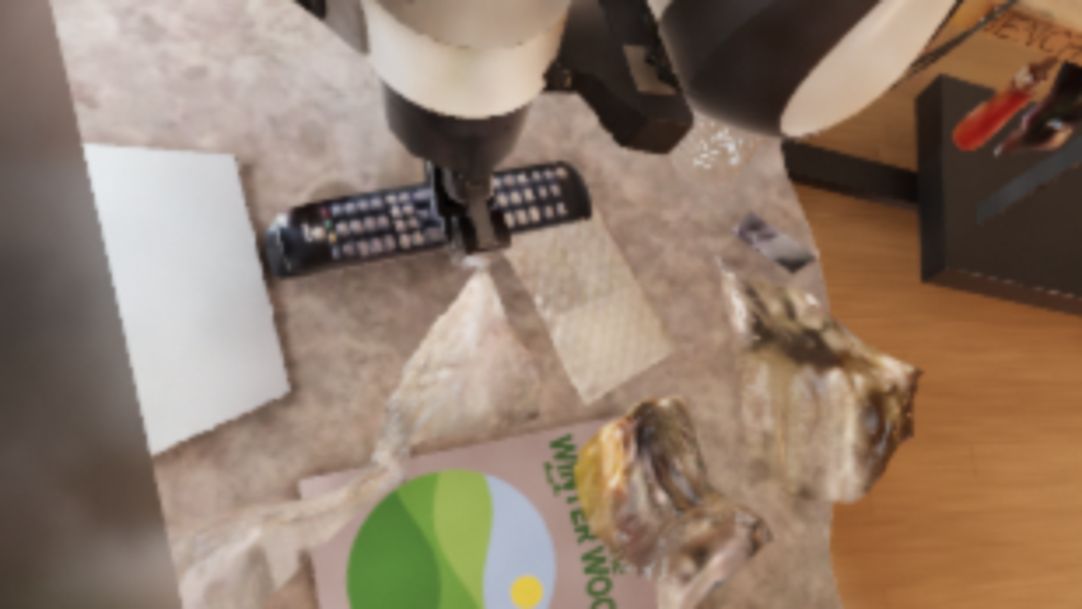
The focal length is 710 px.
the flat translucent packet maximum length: 123 mm
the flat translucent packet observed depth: 506 mm
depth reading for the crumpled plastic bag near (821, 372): 520 mm
